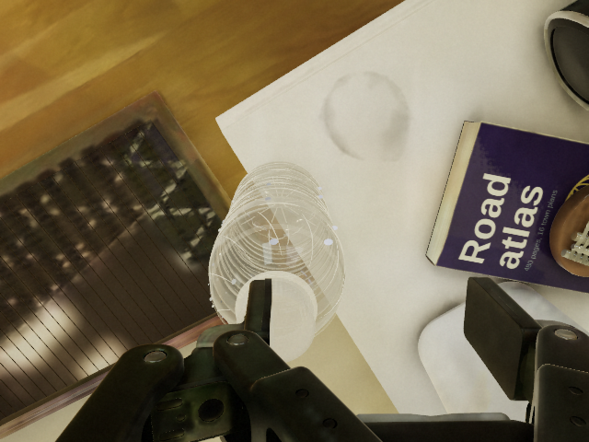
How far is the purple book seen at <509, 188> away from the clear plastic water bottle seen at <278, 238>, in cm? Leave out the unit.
20.7
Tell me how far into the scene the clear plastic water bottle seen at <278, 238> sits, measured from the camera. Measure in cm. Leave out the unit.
19.7
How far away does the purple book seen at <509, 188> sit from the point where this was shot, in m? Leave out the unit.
0.334
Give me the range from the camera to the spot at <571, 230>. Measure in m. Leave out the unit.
0.325
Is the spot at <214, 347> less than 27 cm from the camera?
yes
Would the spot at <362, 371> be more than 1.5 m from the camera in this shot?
no
